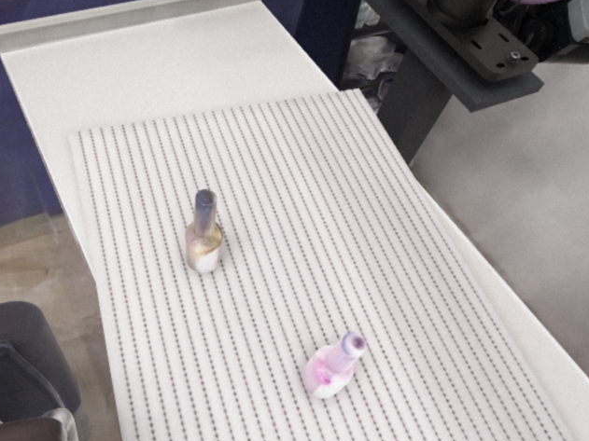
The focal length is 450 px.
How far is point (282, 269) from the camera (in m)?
0.35
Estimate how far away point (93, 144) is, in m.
0.40
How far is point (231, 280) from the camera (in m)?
0.34
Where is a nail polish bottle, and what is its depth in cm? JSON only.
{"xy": [321, 388], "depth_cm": 28.5}
